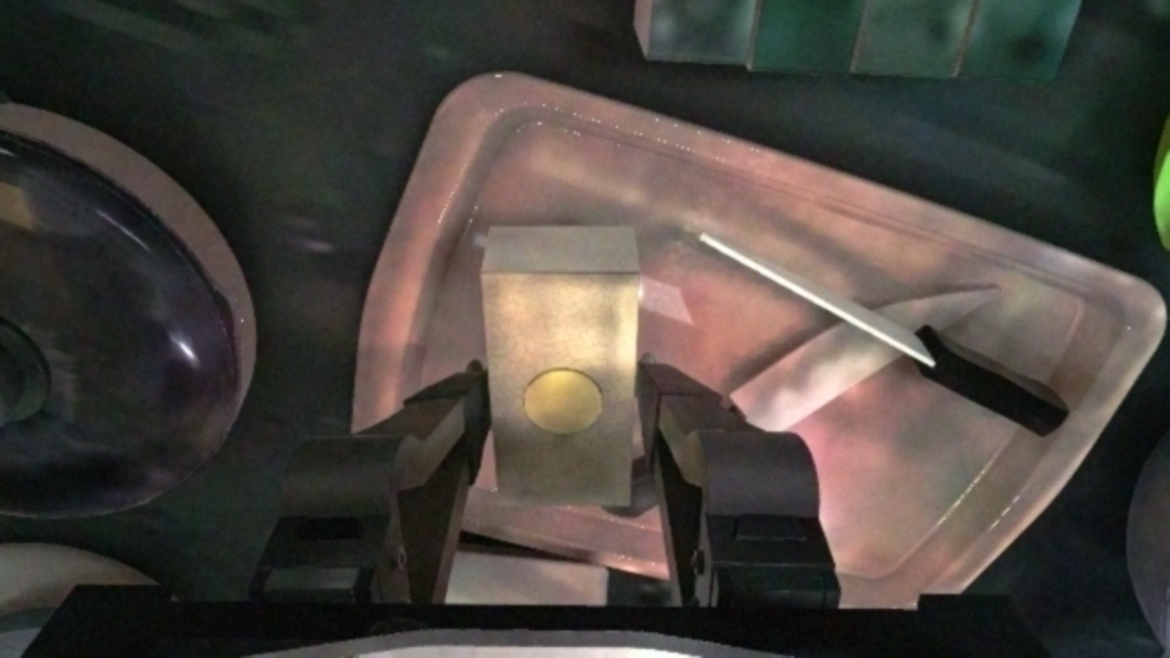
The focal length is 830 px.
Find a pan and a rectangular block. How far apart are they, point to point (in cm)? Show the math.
Pan: pixel (234, 300), depth ≈ 20.6 cm
Rectangular block: pixel (547, 326), depth ≈ 18.8 cm
Difference across the image ≈ 7.8 cm
Depth difference = 20.6 - 18.8 = 1.8 cm
Total distance = √(difference across the image² + depth difference²) = √(7.8² + 1.8²) = 8.0 cm
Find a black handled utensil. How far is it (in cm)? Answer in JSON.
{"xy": [1037, 413], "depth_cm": 24.4}
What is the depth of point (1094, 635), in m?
0.329
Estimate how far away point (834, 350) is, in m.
0.245
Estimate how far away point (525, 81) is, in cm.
20.0
